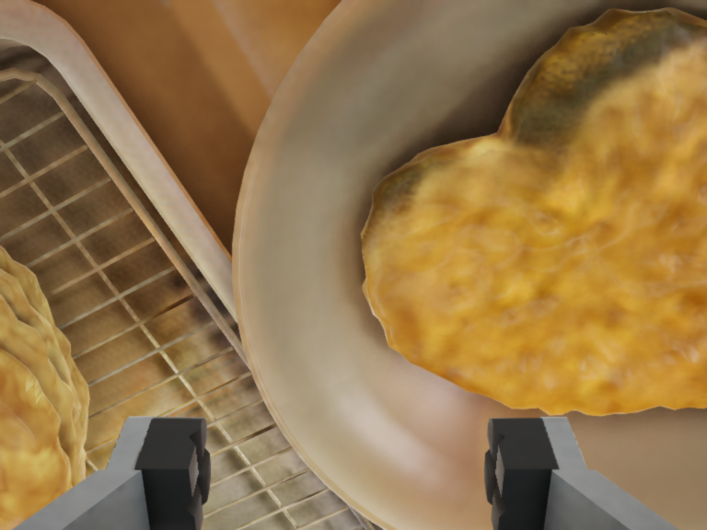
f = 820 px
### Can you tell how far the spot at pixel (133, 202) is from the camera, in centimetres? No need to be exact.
That's 26cm.

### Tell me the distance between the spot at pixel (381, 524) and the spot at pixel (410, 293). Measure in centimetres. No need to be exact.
About 8cm.

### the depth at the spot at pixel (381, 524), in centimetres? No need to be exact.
It's roughly 26cm from the lens.

